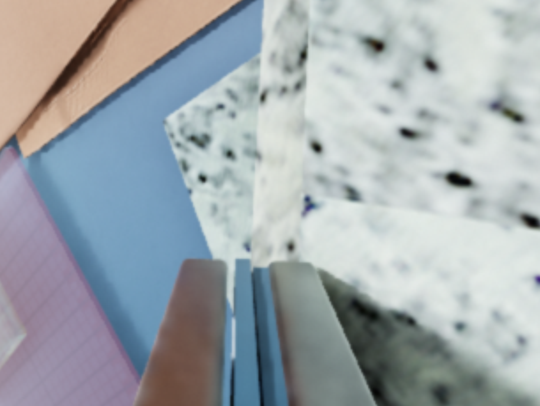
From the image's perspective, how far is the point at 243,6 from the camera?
171 mm

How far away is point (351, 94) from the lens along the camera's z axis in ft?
0.28

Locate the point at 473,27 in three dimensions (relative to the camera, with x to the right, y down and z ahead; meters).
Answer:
(0.021, -0.018, 0.077)

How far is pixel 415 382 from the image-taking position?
0.283ft

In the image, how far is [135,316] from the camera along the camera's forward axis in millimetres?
212

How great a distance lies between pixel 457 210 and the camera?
0.263 feet

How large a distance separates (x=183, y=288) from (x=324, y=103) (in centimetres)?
2.9

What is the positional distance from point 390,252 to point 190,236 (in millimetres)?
113

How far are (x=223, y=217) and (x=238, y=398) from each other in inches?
4.07

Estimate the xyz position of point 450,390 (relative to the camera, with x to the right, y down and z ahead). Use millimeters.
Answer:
(21, 22, 84)

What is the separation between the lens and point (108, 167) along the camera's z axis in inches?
8.20

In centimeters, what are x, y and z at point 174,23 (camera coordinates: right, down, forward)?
(-2.5, -4.6, 18.2)

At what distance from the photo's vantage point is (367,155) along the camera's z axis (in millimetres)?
86

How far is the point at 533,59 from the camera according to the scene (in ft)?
0.24

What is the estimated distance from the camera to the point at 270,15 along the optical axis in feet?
0.38

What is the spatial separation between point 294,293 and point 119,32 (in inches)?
5.33
